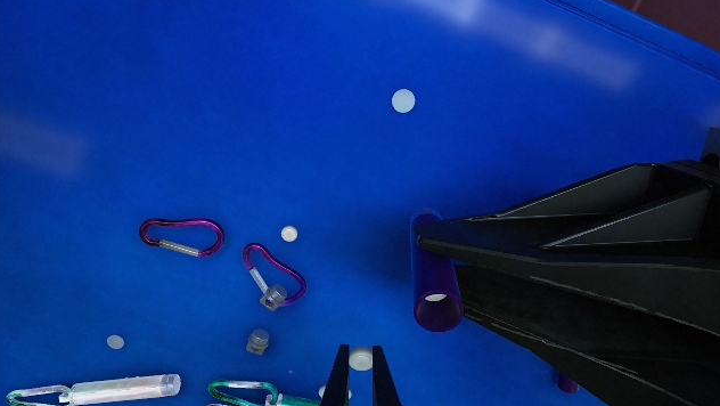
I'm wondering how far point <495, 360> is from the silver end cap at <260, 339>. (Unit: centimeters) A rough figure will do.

15 centimeters

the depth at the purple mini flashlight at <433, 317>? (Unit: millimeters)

117 millimeters

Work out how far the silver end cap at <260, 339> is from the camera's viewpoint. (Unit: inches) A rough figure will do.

10 inches

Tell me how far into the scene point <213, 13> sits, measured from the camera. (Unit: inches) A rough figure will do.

8 inches

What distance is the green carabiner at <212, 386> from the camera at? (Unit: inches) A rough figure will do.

11 inches

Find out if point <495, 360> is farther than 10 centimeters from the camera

yes

